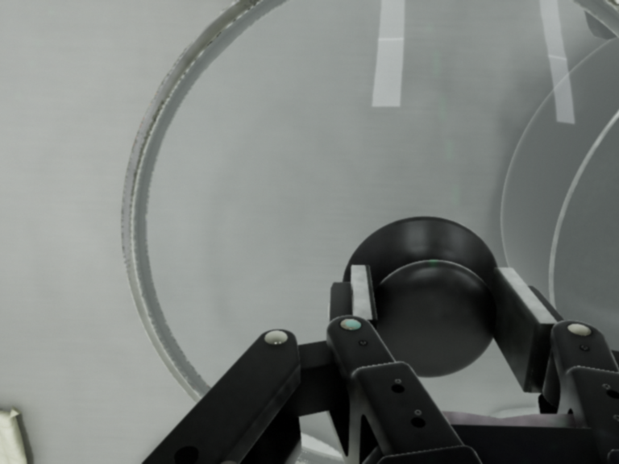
Question: Which sits in front relative to the camera, the surface at (53, 319) or the surface at (35, 53)?
1: the surface at (53, 319)
2: the surface at (35, 53)
Answer: 2

Question: Which sits in front relative to the camera, the surface at (431, 336) or the surface at (32, 387)?
1: the surface at (32, 387)
2: the surface at (431, 336)
Answer: 2

Question: Which sits in front relative to the camera, the surface at (421, 293) or the surface at (116, 348)?
1: the surface at (421, 293)
2: the surface at (116, 348)
Answer: 1

